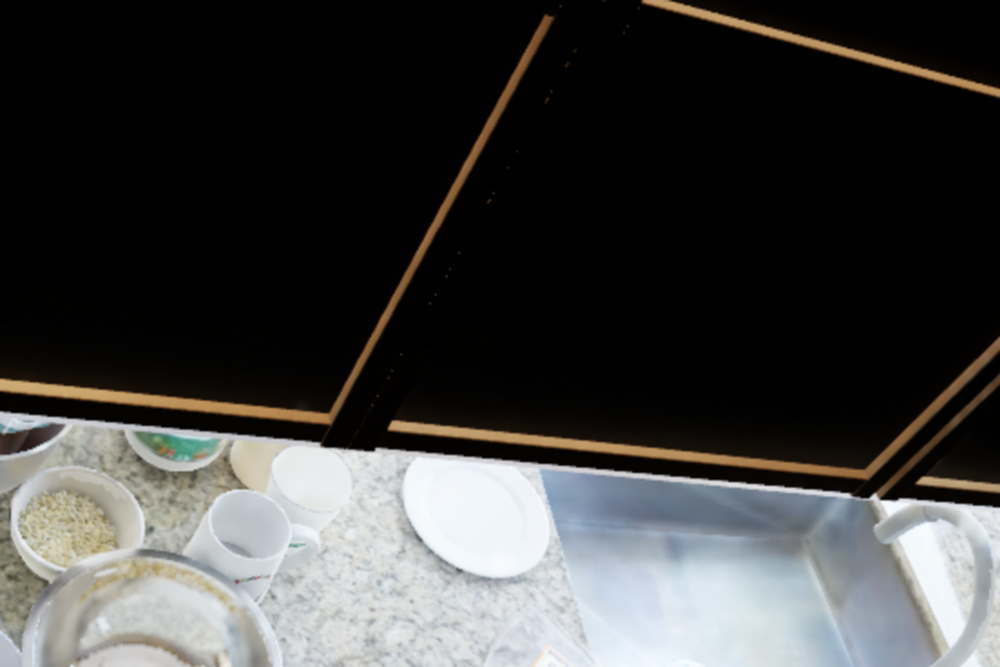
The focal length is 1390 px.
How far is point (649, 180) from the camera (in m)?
0.72
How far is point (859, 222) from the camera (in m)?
0.78
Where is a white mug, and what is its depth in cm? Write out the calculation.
Location: (238, 531)
Opposite edges: (230, 579), (278, 507)
Size in pixels = √((278 − 230)² + (579 − 507)²) = 87 px
True size ≈ 9.2 cm
Distance = focal length × true size / size in pixels = 1390 × 9.2 / 87 = 147.0 cm
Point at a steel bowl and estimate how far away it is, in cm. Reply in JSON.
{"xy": [142, 617], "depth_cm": 138.0}
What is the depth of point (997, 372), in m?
0.92
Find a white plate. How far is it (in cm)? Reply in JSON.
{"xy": [515, 522], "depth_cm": 167.8}
